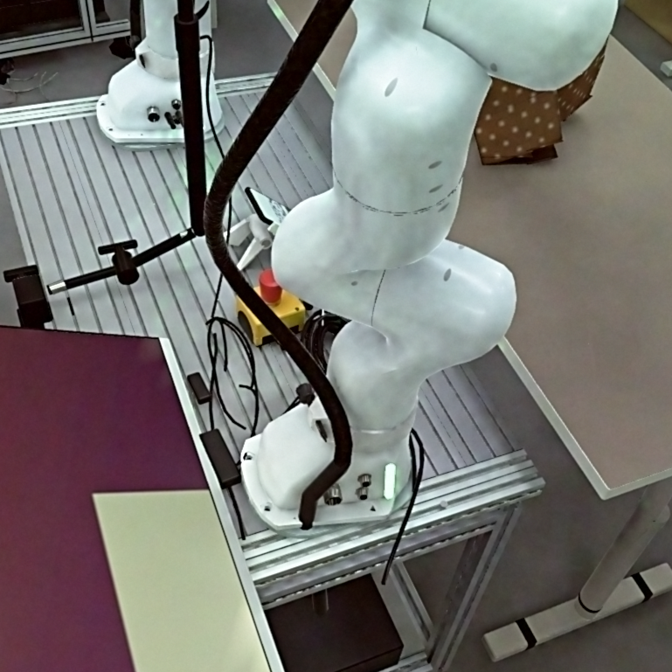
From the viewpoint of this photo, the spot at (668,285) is 1.243m away.
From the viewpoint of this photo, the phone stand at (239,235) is 1.410m away.
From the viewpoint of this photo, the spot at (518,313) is 1.184m away.
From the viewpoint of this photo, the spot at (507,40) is 0.596m away.
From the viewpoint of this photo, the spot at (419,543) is 1.143m away.
